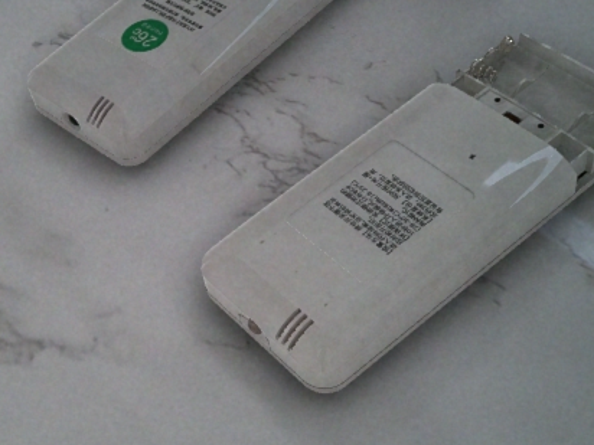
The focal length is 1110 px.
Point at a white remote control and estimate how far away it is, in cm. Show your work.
Pixel: (552, 124)
Endpoints: (370, 129), (486, 270)
Size in the image = √((486 − 370)² + (270 − 129)²) = 183 px
Actual size ≈ 5.4 cm
Distance from the camera = focal length × actual size / size in the image = 1110 × 5.4 / 183 = 32.8 cm
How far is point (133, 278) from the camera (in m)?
0.33
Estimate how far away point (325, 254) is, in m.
0.30
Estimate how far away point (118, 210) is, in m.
0.35
